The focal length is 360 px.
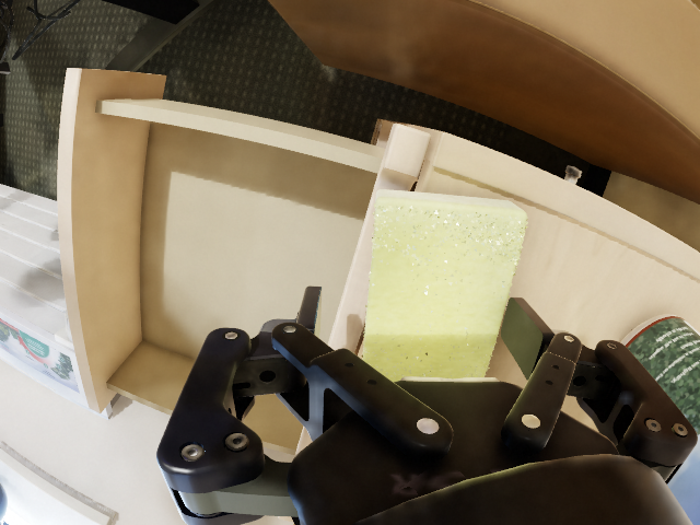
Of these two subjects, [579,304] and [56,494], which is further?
[56,494]

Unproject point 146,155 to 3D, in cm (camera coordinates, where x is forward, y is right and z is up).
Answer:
(34.9, -22.7, 11.9)

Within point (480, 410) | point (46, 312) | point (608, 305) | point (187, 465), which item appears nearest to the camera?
point (187, 465)

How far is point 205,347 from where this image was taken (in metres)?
0.100

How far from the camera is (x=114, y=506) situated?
0.331m

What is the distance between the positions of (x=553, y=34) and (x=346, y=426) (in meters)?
0.228

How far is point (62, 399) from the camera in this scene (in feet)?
1.436

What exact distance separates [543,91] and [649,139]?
121 millimetres

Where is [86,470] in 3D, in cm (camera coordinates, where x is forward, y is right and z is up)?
(35.7, -36.9, -29.2)

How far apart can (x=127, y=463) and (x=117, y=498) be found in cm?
6.1

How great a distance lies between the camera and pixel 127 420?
18.22 inches

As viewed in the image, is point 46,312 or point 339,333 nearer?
point 339,333

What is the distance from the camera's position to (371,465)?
67 mm

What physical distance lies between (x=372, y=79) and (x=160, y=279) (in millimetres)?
650

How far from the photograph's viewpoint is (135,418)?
1.550ft

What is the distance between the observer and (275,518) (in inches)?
15.87

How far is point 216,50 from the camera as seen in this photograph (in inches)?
30.01
